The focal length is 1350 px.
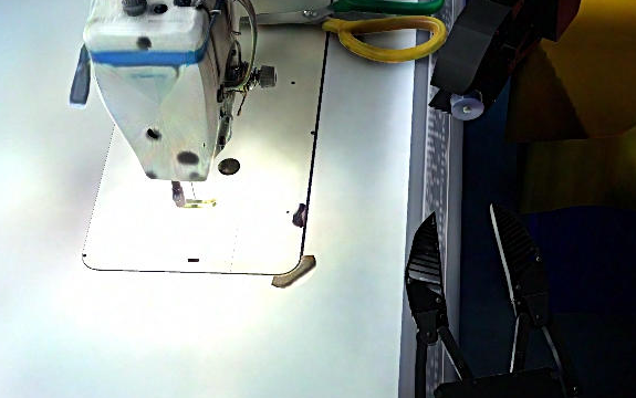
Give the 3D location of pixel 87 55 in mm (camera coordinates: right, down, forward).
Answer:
(-164, -102, 959)

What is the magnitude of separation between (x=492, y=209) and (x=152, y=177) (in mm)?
308

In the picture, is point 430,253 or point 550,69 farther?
point 550,69

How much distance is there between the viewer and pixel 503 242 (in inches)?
33.23

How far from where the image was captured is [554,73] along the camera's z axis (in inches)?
58.41

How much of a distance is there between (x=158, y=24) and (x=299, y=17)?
1.073 feet

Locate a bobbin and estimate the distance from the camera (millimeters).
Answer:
[461,111], 855 millimeters

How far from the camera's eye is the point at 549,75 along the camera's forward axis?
1.486 meters

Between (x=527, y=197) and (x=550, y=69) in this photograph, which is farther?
(x=527, y=197)

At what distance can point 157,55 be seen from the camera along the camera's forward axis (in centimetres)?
94.0

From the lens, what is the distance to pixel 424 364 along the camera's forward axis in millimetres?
836

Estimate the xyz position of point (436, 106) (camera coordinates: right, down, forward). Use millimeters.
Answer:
(76, -59, 871)

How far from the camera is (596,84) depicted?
1.478 m

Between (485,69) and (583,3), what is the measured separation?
2.033 ft

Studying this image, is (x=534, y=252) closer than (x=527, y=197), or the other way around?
(x=534, y=252)

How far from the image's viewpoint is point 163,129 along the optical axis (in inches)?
39.32

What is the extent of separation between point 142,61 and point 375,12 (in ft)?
1.168

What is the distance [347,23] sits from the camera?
1.226 metres
